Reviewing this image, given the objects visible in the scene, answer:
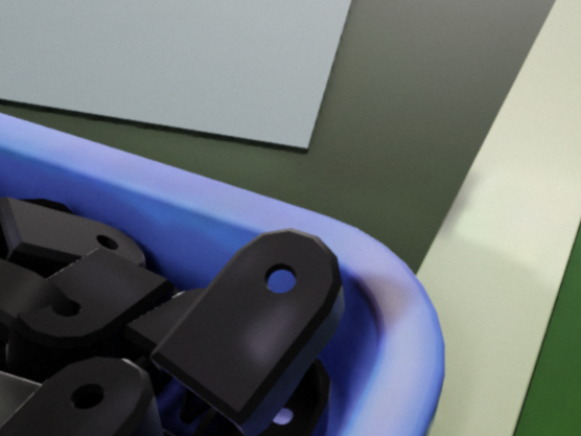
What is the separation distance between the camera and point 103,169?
0.258 m

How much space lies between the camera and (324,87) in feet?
1.257

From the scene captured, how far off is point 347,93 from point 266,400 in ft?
0.770

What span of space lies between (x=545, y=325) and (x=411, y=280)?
0.228 ft

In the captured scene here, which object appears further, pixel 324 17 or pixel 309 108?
pixel 324 17

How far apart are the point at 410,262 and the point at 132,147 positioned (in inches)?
5.09

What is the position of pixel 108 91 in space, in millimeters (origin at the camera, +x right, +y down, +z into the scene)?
(-84, -58, 371)

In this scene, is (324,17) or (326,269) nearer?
(326,269)

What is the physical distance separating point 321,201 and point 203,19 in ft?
0.491

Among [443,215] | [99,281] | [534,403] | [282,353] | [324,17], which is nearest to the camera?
[282,353]

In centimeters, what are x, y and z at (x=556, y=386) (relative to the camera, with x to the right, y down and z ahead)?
(8.3, 5.2, 25.2)

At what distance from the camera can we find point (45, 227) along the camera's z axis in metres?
0.231

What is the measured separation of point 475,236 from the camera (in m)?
0.296

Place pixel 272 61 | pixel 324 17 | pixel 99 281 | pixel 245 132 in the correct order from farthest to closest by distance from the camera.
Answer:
pixel 324 17 > pixel 272 61 > pixel 245 132 > pixel 99 281

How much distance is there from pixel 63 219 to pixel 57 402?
0.081 metres

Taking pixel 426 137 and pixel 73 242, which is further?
pixel 426 137

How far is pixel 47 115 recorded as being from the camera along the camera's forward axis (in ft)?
1.181

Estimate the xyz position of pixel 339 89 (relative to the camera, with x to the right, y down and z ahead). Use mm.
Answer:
(23, -62, 387)

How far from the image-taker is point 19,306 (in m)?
0.202

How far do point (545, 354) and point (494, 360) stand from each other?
0.019m

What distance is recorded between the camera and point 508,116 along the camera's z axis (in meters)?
0.353

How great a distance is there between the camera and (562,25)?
41.6 cm

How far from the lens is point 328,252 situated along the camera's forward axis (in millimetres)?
185
